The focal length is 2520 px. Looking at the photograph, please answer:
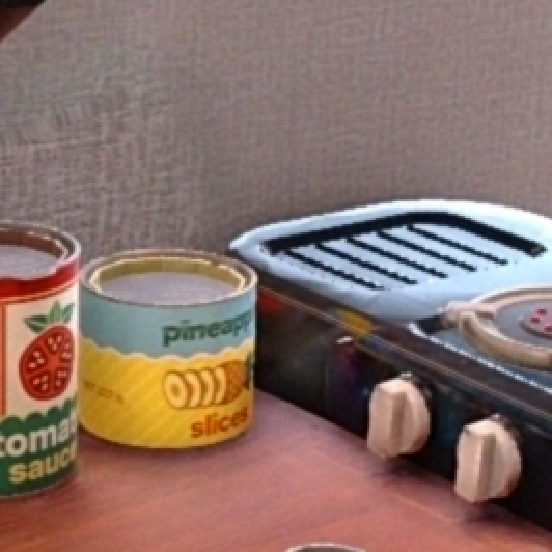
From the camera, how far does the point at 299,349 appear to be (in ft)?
3.127

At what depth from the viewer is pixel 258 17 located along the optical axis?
102.6cm

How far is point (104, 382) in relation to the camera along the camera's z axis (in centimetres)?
91.5

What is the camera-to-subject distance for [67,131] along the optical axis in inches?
38.73

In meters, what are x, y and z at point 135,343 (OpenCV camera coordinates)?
(-0.050, 0.024, 0.903)

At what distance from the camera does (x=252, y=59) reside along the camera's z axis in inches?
40.54

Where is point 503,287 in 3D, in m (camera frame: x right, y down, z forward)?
(0.087, 0.004, 0.965)

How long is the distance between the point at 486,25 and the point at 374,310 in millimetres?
217

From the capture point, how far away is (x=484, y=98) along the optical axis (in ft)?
3.659

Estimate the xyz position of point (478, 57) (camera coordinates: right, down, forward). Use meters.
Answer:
(0.089, -0.097, 1.106)

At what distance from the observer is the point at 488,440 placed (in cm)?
84.7

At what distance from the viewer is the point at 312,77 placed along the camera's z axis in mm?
1052

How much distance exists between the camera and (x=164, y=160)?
1.016 m
